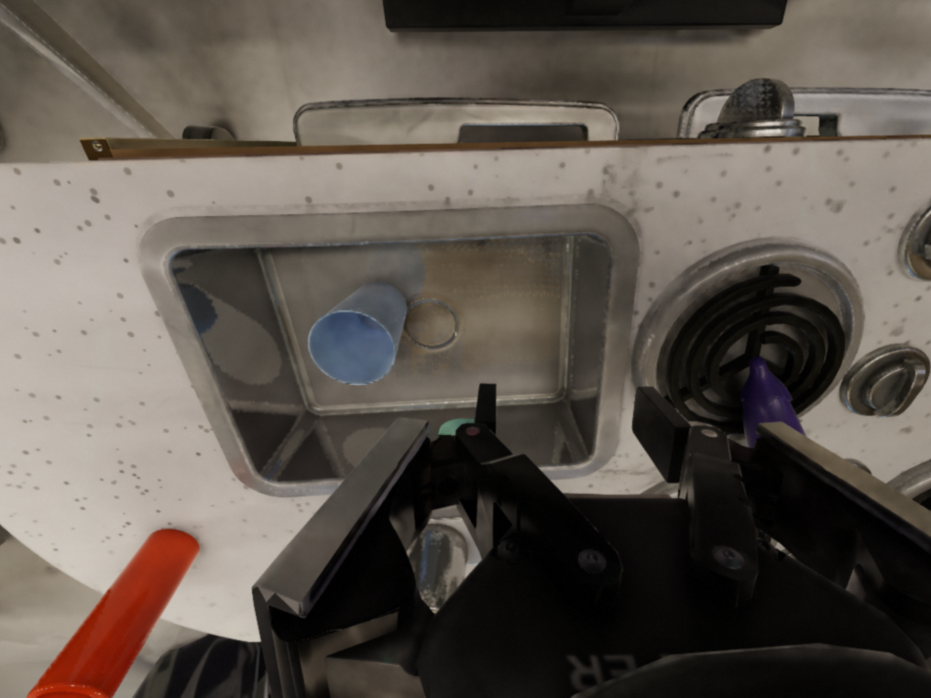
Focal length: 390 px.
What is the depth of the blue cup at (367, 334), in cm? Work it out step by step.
Physical span ≈ 7.1 cm
Edges: (321, 370), (406, 305)
Apparent span = sqrt((406 - 321)^2 + (370 - 305)^2) = 107 px
Distance = focal length * physical span / apparent span = 390 * 7.1 / 107 = 25.9 cm
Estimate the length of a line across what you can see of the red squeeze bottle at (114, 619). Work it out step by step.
Physical span ≈ 3.6 cm
Edges: (95, 605), (144, 643)
Apparent span = sqrt((144 - 95)^2 + (643 - 605)^2) = 62 px
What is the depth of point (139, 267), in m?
0.192
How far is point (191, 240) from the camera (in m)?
0.186
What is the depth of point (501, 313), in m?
0.290
